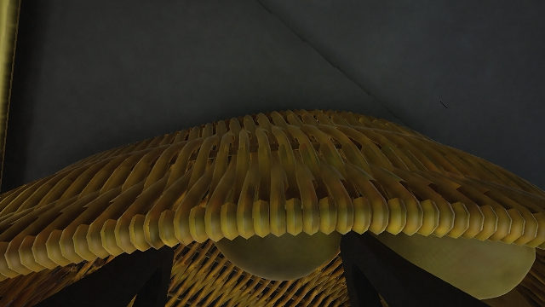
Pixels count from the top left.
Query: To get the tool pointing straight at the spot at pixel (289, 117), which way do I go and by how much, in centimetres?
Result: 1.3cm right, 3.7cm up
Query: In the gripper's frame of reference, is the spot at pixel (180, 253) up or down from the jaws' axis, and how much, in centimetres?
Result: 3.8cm down
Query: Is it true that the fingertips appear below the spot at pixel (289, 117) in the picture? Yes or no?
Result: yes
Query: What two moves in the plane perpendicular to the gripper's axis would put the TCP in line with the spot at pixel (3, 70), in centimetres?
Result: 8.4cm left, 5.7cm up
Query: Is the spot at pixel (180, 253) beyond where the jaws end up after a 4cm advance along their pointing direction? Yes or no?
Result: no
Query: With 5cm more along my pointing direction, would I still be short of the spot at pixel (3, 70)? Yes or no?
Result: no
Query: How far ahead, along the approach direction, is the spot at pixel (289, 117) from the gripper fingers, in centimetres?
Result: 2.3cm
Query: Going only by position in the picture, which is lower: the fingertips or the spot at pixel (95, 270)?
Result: the spot at pixel (95, 270)
